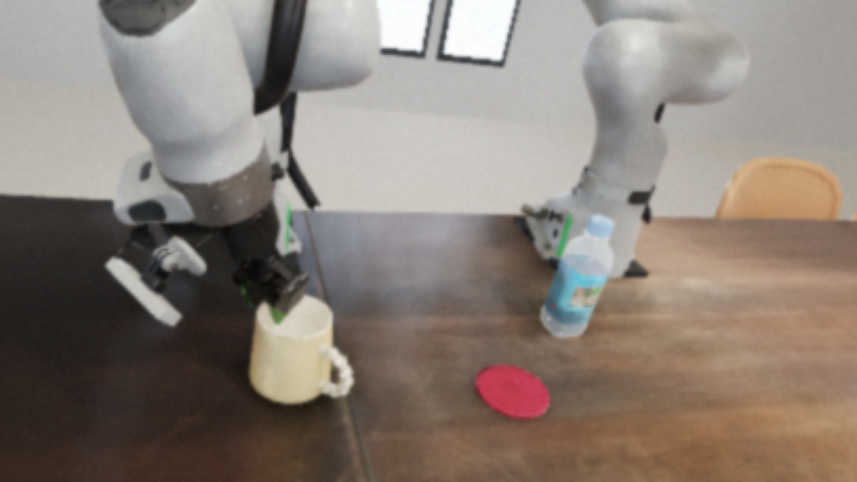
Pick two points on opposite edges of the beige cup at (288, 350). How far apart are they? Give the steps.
True span: about 8.9 cm
Opposite edges: (250, 357), (332, 344)
Span in pixels = sqrt((332 - 250)^2 + (357 - 344)^2) = 83 px
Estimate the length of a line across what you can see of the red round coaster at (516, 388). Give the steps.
True span: about 9.1 cm
Opposite edges: (478, 374), (547, 409)
Span in pixels = sqrt((547 - 478)^2 + (409 - 374)^2) = 77 px
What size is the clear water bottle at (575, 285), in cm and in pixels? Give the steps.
True span: about 14.7 cm
Opposite edges: (555, 334), (596, 238)
Span in pixels = sqrt((596 - 555)^2 + (334 - 238)^2) = 104 px
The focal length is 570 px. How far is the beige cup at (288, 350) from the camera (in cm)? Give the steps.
Distance = focal length * true span / span in pixels = 570 * 8.9 / 83 = 61.1 cm
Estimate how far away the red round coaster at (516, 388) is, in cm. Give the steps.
Distance = focal length * true span / span in pixels = 570 * 9.1 / 77 = 67.4 cm
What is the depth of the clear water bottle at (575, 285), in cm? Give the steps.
Distance = focal length * true span / span in pixels = 570 * 14.7 / 104 = 80.6 cm
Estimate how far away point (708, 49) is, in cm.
80.3
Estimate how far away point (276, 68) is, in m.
0.421
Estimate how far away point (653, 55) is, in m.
0.776
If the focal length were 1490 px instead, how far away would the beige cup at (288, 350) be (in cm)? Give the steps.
Distance = focal length * true span / span in pixels = 1490 * 8.9 / 83 = 159.8 cm
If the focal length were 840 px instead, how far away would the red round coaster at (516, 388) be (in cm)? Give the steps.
Distance = focal length * true span / span in pixels = 840 * 9.1 / 77 = 99.3 cm
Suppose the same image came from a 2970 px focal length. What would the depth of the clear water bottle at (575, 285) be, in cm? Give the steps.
Distance = focal length * true span / span in pixels = 2970 * 14.7 / 104 = 419.8 cm
